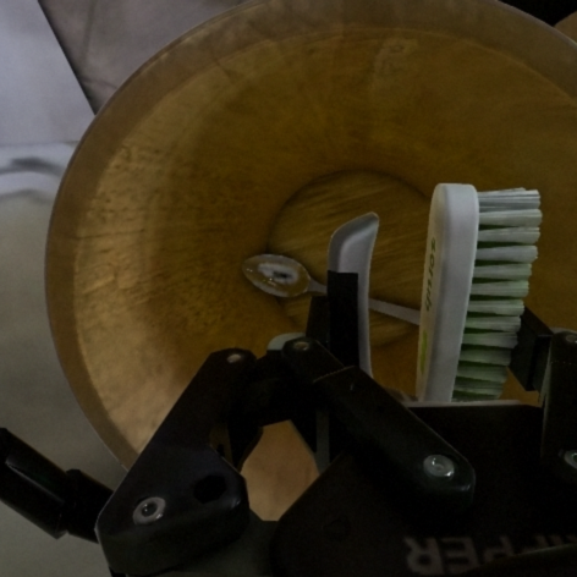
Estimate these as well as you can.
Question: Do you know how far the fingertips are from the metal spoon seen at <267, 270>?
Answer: About 0.175 m

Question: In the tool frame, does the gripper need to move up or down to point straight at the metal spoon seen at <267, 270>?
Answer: Down

